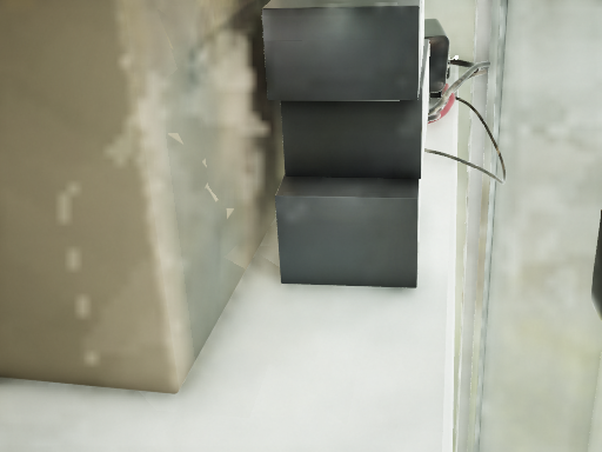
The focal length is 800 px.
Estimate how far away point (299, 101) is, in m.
0.42
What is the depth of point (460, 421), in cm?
101.8
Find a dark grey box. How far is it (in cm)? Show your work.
Position in the image: (309, 240)
Edge pixels: (277, 230), (419, 233)
Apparent size = √((419 − 277)² + (233 − 230)²) = 142 px
Physical size ≈ 7.4 cm
Depth = focal length × physical size / apparent size = 800 × 7.4 / 142 = 41.7 cm
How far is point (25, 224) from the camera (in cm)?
32.7
